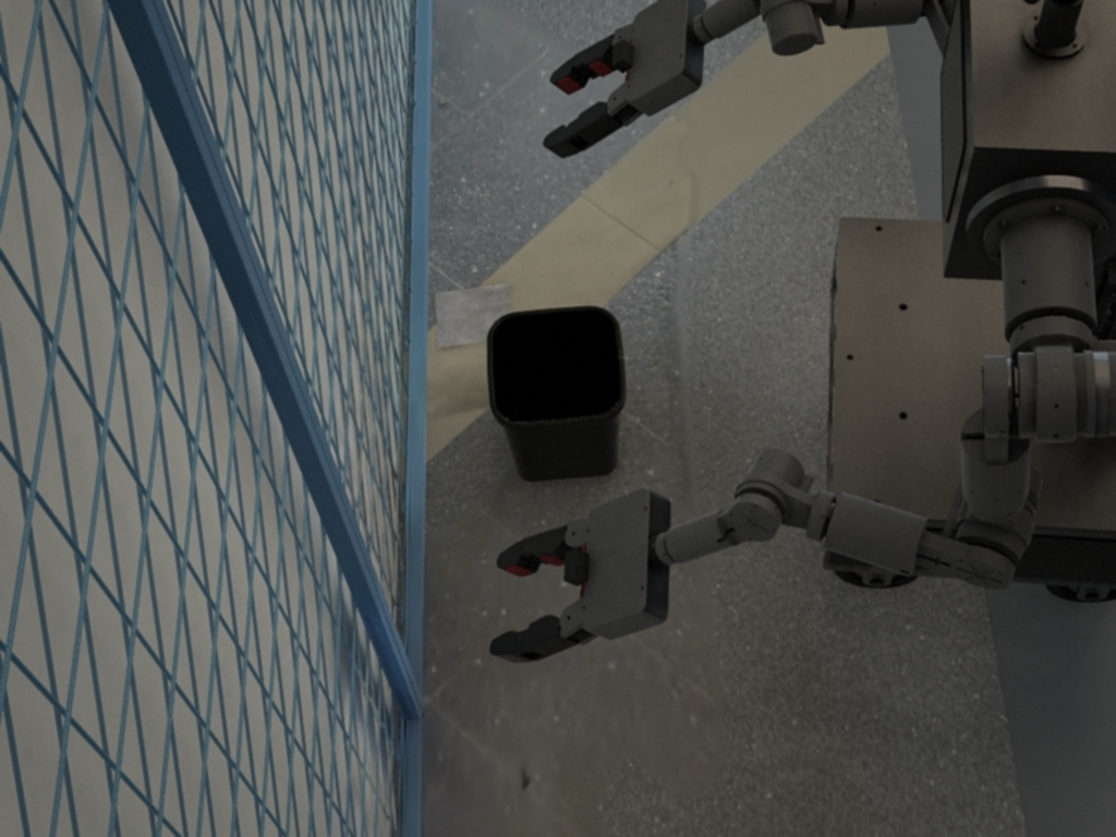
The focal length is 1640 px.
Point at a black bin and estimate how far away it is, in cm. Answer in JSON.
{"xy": [572, 426], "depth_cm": 258.7}
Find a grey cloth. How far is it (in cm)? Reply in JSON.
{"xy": [453, 308], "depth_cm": 298.4}
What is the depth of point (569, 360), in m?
2.796
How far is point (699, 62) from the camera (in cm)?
241.1
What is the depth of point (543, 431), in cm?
261.4
